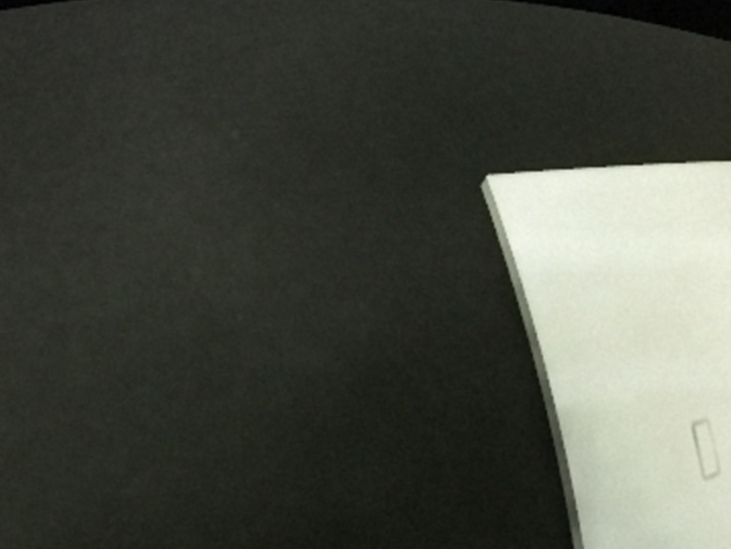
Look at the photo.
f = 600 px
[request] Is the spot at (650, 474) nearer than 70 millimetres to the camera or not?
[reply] No.
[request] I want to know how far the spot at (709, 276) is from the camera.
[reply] 212 millimetres.
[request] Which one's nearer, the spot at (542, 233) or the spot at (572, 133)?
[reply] The spot at (542, 233).
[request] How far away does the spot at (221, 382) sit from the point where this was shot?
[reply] 169 millimetres.
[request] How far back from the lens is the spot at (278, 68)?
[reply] 220 millimetres.
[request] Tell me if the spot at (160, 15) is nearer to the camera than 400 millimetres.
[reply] Yes.
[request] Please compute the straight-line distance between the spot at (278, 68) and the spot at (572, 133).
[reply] 121 millimetres.
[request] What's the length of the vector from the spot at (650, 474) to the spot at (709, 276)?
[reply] 83 millimetres.
